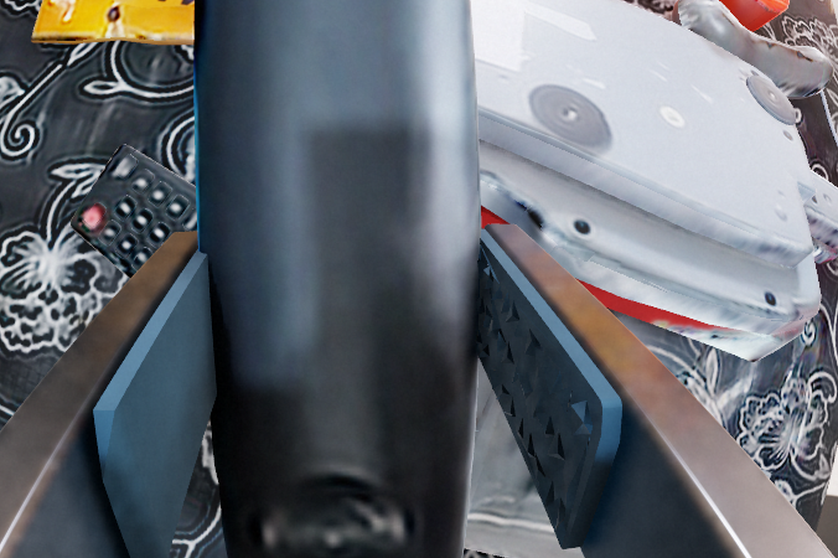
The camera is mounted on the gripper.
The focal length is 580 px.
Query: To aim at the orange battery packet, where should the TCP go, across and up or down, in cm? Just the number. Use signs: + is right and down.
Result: -10.3, -6.6
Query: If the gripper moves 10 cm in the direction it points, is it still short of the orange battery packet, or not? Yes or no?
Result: yes
